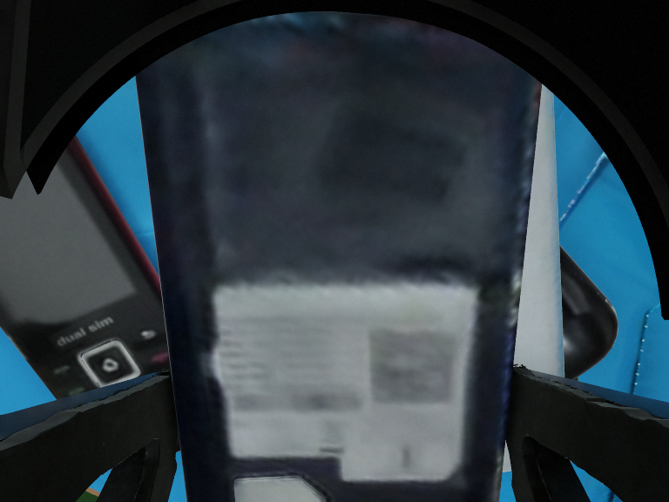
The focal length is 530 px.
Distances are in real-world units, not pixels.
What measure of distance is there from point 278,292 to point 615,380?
0.514ft

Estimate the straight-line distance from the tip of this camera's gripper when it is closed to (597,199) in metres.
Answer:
0.12

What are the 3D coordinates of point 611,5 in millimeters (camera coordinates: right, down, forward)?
(8, -7, 16)

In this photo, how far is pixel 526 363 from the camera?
0.460 ft

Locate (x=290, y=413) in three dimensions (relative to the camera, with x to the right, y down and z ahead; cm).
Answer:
(-0.8, 2.9, 9.5)

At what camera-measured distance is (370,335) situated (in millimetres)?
90

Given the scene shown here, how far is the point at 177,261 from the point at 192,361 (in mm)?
18

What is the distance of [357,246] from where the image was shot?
85 mm

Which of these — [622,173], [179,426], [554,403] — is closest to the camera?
[622,173]

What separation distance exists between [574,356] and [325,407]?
9.1cm

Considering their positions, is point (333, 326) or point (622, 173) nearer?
point (622, 173)

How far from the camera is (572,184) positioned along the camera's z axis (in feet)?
0.55

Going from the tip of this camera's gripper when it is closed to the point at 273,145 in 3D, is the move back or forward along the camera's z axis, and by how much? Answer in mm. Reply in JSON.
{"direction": "back", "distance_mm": 21}

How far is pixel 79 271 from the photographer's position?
0.17 meters

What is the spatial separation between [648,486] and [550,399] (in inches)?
0.92

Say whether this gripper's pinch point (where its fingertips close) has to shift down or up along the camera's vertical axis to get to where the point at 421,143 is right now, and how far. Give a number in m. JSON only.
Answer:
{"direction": "up", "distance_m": 0.045}

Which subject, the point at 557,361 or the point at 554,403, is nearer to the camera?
the point at 554,403

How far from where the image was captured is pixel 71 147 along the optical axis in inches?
6.19

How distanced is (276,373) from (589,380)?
144mm

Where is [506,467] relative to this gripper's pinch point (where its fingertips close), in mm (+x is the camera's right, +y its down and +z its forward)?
(48, 34, 50)

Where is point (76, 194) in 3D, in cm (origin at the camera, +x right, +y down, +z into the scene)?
(-7.8, -1.7, 15.9)

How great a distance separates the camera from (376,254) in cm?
8.6

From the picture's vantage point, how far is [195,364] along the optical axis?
92mm

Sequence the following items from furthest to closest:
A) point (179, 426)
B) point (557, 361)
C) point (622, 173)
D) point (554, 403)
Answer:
point (557, 361), point (179, 426), point (554, 403), point (622, 173)

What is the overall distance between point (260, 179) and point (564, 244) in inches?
5.04

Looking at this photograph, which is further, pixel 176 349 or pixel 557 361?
pixel 557 361

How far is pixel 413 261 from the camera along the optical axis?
8.6 cm
